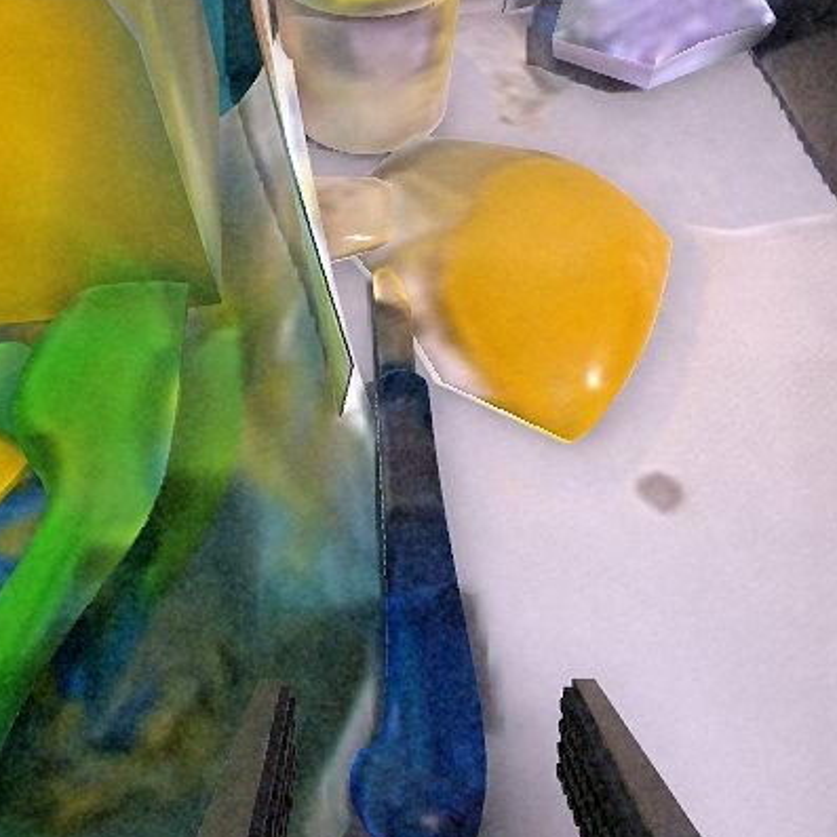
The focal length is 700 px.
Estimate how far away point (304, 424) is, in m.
0.241
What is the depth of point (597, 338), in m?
0.228
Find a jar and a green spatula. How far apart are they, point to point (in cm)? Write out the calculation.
Jar: at (357, 79), depth ≈ 26.6 cm
Green spatula: at (83, 454), depth ≈ 20.8 cm
Offset across the image ≈ 16.0 cm
Depth offset = 26.6 - 20.8 = 5.8 cm
Straight-line distance = sqrt(offset across the image^2 + depth offset^2) = sqrt(16.0^2 + 5.8^2) = 17.0 cm
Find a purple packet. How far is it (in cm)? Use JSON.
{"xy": [627, 17], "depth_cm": 27.8}
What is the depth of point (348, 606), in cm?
21.1
